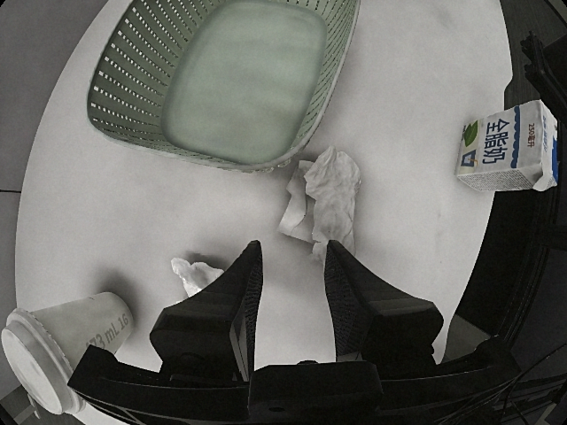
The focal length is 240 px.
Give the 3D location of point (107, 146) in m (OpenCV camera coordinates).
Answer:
(-0.180, -0.068, 0.196)

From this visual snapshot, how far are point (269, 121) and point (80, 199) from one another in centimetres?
21.8

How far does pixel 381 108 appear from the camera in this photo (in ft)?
0.653

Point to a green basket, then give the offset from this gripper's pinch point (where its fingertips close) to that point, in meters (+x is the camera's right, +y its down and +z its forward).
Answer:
[274,86], offset (-0.014, -0.134, 0.070)

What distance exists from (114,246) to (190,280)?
107 mm

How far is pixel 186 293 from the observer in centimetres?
20.1

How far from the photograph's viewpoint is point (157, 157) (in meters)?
0.197

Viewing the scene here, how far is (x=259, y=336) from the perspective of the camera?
20.4cm

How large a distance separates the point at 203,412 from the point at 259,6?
0.991 feet

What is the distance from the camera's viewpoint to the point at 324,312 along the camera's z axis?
204mm

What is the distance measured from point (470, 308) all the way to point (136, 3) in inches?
24.04

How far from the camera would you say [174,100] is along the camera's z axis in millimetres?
193

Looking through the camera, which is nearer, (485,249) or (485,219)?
(485,219)

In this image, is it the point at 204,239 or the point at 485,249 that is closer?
the point at 204,239

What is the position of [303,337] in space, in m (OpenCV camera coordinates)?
(0.019, 0.117, 0.204)

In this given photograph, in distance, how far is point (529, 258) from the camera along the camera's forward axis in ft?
0.783

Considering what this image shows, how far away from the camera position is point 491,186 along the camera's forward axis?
0.169m

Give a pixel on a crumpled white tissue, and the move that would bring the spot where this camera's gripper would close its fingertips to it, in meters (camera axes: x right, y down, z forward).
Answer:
(330, 217), offset (0.029, -0.019, 0.052)

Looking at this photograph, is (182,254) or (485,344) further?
(182,254)
